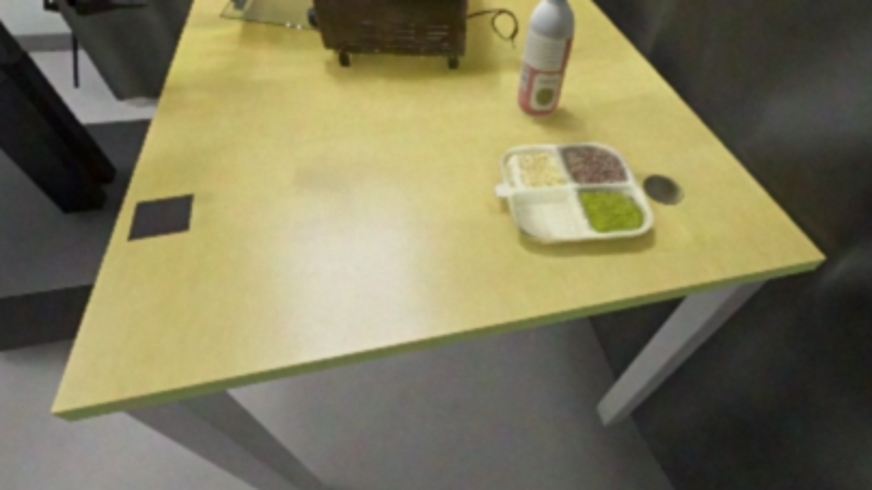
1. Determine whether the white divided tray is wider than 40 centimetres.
no
